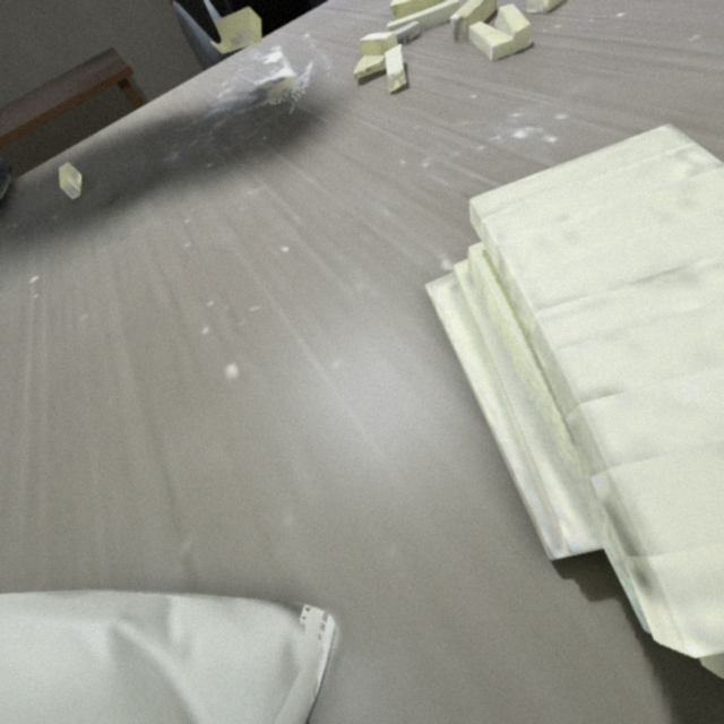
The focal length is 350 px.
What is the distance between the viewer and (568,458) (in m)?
0.072

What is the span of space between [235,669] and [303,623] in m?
0.016

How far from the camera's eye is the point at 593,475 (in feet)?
0.184

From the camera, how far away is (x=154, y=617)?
79 mm

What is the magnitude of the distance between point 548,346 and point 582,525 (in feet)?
0.121

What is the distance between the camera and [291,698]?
7.6cm

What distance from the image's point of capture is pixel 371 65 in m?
0.248

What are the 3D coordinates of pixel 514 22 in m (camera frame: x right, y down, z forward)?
(0.094, -0.210, 0.216)

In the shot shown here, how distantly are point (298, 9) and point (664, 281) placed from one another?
736mm

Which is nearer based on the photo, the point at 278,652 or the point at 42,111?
the point at 278,652

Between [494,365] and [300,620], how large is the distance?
0.080 metres

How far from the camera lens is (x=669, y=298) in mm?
62

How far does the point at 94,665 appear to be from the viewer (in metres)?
0.066

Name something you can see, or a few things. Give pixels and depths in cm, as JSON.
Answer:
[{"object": "pale cream rectangular slab", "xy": [467, 335], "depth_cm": 11.0}, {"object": "pale yellow block", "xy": [240, 25], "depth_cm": 25.3}]

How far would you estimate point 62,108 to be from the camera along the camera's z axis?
1502mm

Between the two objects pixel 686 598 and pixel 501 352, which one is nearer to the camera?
pixel 686 598

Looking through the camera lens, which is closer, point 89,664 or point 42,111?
point 89,664

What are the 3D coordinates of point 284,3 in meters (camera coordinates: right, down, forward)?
(-0.118, -0.546, 0.533)
